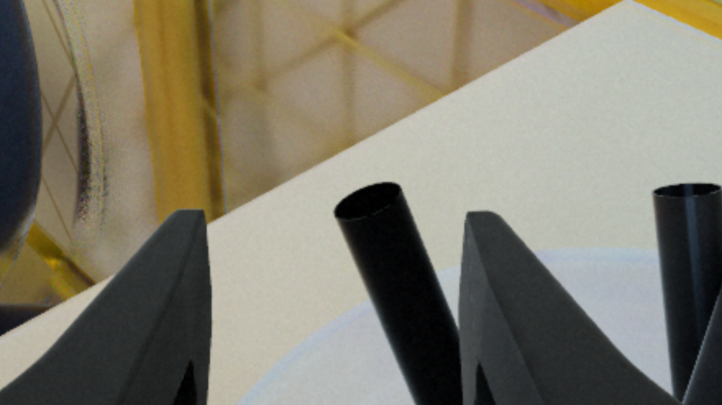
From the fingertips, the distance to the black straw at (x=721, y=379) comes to 91 millimeters.
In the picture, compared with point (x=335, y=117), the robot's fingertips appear lower.
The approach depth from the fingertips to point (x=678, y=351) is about 48 millimeters.
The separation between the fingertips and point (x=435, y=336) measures 73 millimeters.
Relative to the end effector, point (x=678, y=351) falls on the right.
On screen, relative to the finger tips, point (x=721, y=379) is lower.
